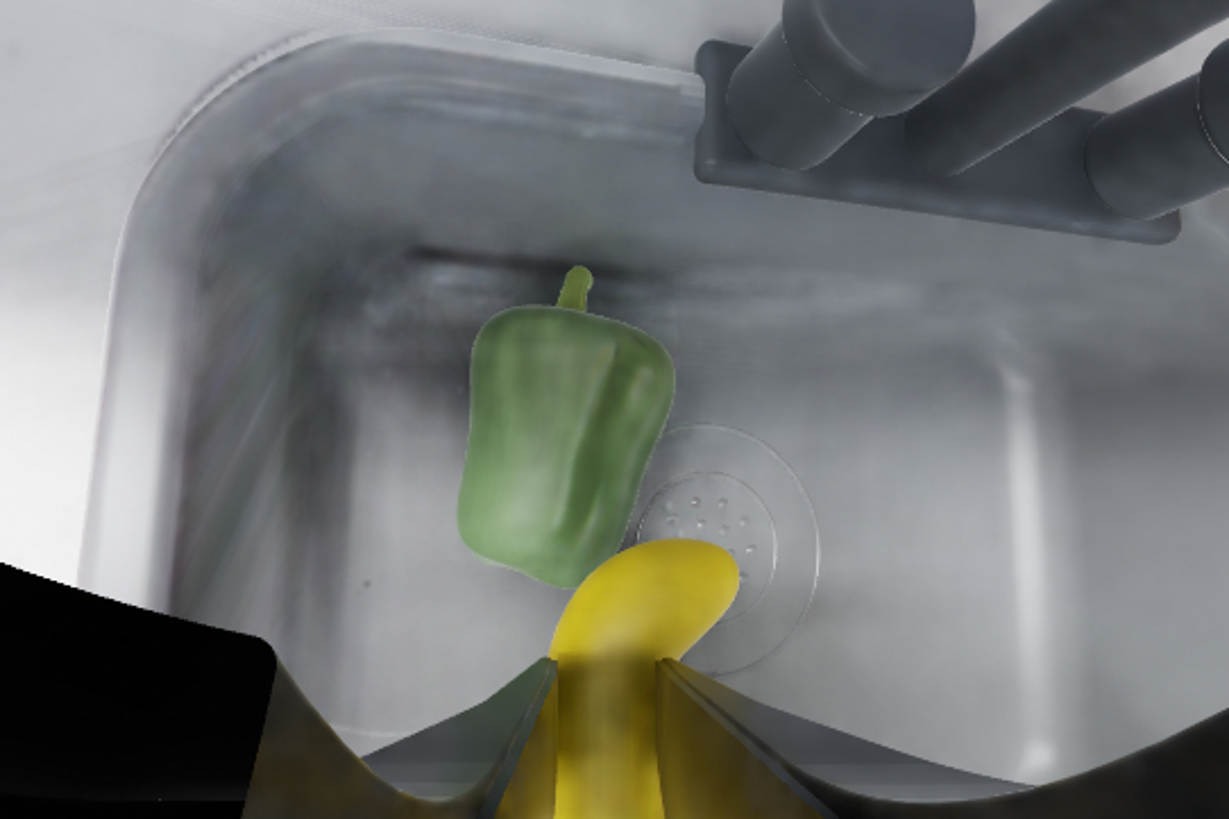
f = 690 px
Q: Edge to edge, how wide is the green bell pepper?
A: ~4.0 cm.
Q: Where along the depth axis is the green bell pepper, counting from the camera?
A: ~13.5 cm.
